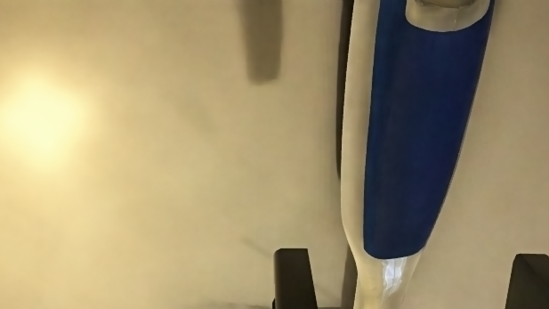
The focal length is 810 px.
Along its own axes, the gripper should go toward the surface at (36,65) by 76 mm to the left and 43 mm up.
To be level with the surface at (36,65), the gripper must still advance 21 mm.
Distance from the claw tips to the surface at (91,250) is estimated at 83 mm.
In the gripper frame, the vertical correction needed to align with the surface at (398,185) is 17 mm up.
